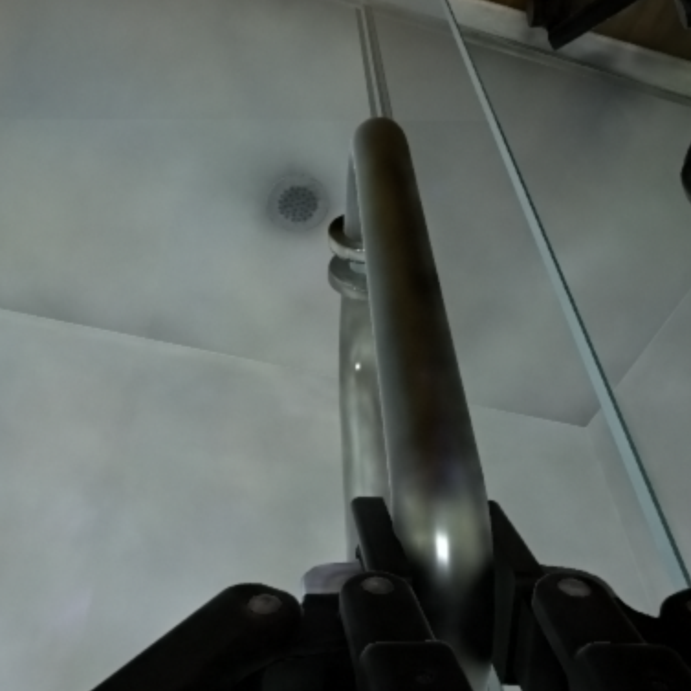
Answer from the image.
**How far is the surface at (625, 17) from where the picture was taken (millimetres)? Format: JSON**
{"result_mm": 1202}

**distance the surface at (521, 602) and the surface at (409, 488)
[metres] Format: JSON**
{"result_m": 0.028}

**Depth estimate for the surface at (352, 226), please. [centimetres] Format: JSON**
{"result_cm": 30.7}

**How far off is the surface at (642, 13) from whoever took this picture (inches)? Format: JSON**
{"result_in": 47.3}

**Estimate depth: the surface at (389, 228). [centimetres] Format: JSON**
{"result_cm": 21.1}

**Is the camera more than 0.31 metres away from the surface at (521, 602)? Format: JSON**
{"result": false}

